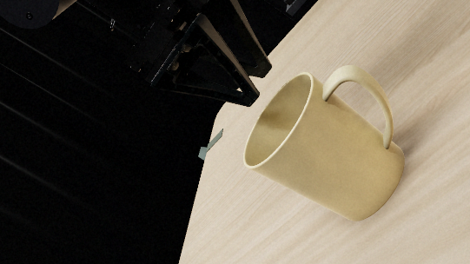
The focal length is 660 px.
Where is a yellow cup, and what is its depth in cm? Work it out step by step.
Location: (364, 159)
Edges: (269, 100), (403, 169)
Span in pixels = √((403 - 269)² + (169 - 100)²) = 151 px
True span ≈ 12.2 cm
Distance from the camera = focal length · true span / span in pixels = 660 · 12.2 / 151 = 53.3 cm
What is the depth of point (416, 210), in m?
0.47
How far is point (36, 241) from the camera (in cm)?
189.7
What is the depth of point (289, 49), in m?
0.93
